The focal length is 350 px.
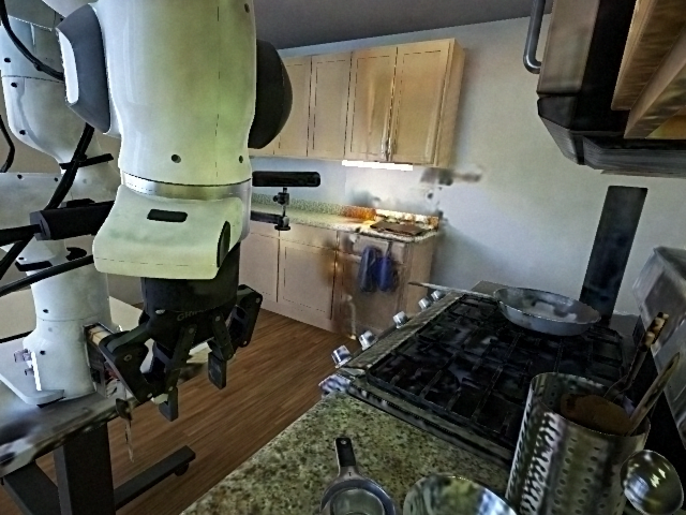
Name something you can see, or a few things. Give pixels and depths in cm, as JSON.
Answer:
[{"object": "silver utensil", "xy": [645, 481], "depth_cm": 24.3}, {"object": "dark rectangular panel", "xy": [606, 276], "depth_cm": 114.4}, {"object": "silver pan", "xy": [575, 320], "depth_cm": 104.2}, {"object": "reddish-brown utensil", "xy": [593, 412], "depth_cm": 34.3}, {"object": "cast iron stove grates", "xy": [442, 410], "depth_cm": 61.5}, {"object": "large wooden spoon", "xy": [667, 373], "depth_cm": 32.4}]

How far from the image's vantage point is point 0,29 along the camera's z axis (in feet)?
1.691

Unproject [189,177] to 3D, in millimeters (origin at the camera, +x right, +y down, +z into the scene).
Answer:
(-95, -50, 218)

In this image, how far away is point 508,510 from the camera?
409mm

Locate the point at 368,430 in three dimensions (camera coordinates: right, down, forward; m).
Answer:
(0.042, 0.290, 0.587)

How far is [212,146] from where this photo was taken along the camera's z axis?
0.723 feet

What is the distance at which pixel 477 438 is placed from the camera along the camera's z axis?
1.856ft

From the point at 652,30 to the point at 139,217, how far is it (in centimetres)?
30.6

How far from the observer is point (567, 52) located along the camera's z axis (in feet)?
1.379

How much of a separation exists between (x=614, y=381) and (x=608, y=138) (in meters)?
0.573

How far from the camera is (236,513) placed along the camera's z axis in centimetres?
43.1

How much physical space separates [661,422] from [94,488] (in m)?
1.098

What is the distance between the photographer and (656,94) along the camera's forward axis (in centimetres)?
22.9

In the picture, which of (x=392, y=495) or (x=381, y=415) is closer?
(x=392, y=495)

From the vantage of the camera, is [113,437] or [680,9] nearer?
[680,9]

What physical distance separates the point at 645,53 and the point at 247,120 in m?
0.260

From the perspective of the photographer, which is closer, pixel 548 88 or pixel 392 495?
pixel 548 88

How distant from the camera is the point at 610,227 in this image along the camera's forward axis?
3.678 feet
